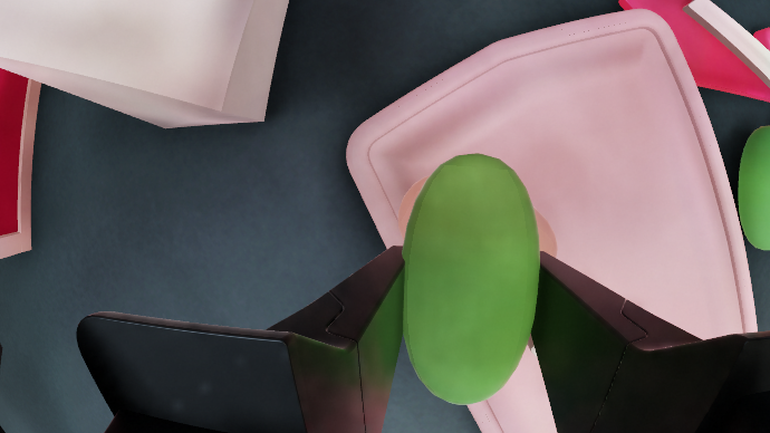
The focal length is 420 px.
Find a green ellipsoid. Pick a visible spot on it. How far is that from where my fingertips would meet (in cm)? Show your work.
Where the fingertips would meet: at (459, 267), depth ≈ 11.1 cm
Green ellipsoid: at (474, 311), depth ≈ 8.8 cm
Ahead = object depth − fingertip depth = 8.8 − 11.1 = -2.3 cm
Right of the fingertips ≈ 0.2 cm
Down from the fingertips ≈ 0.8 cm
Distance = √(ahead² + right² + down²) = √((-2.3)² + 0.2² + 0.8²) = 2.4 cm
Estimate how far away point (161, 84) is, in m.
0.080
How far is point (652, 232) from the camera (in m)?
0.164
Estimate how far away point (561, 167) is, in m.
0.159
